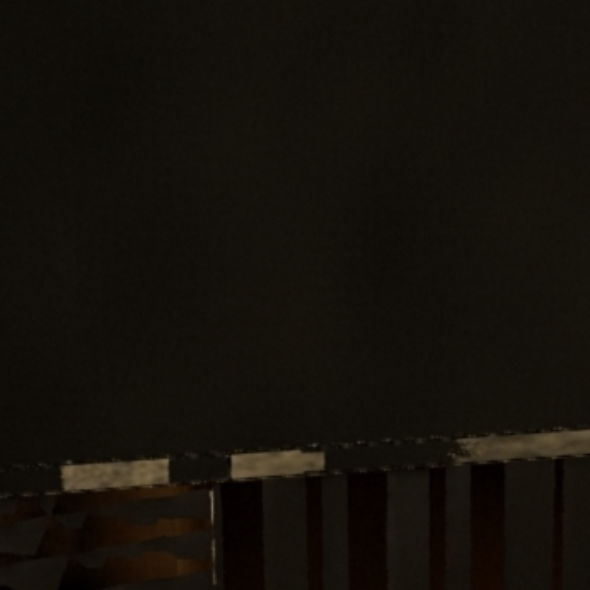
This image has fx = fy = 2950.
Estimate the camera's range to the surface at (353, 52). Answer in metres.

2.85 metres

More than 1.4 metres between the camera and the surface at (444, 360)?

Yes

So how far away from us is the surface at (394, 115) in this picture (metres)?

2.88 metres

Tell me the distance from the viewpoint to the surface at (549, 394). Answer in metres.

3.02 metres

